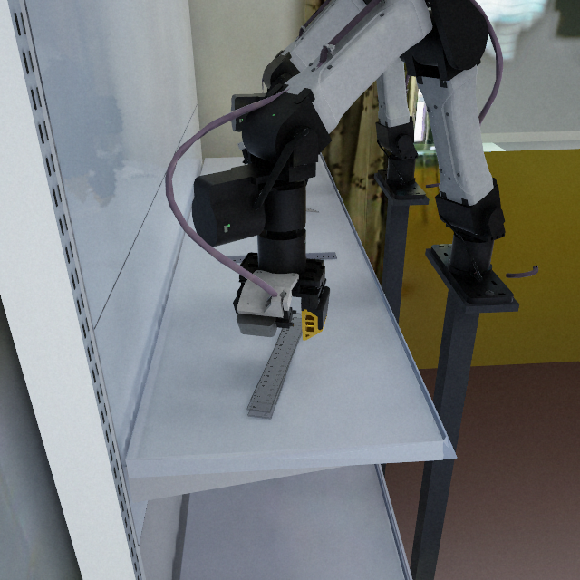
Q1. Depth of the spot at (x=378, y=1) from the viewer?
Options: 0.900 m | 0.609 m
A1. 0.609 m

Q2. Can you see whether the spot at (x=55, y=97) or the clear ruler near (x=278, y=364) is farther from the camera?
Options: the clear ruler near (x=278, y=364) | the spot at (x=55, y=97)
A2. the clear ruler near (x=278, y=364)

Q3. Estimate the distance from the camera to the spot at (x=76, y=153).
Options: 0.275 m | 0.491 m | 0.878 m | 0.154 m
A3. 0.491 m

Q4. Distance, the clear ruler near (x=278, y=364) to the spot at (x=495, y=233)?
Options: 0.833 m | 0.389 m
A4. 0.389 m

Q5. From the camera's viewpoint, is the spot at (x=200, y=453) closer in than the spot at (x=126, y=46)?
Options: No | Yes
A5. Yes

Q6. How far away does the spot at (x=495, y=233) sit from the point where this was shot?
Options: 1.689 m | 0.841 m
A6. 0.841 m

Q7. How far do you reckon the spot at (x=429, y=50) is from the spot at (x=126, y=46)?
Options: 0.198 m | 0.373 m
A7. 0.373 m

